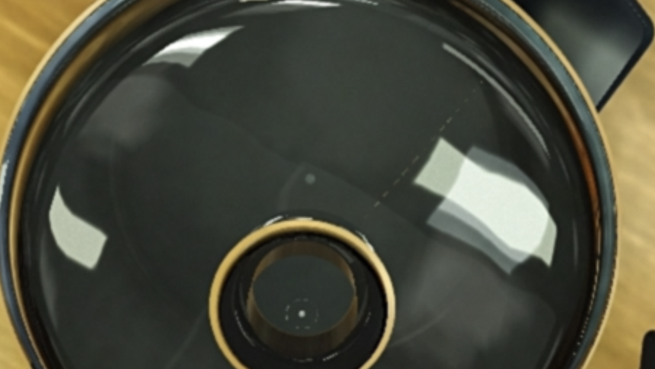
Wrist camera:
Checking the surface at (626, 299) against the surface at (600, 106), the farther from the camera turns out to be the surface at (626, 299).
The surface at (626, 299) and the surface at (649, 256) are 1.4 centimetres apart.
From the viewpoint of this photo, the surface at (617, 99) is 22.5 centimetres away.
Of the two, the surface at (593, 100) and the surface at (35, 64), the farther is the surface at (35, 64).
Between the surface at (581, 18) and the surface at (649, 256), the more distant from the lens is the surface at (649, 256).
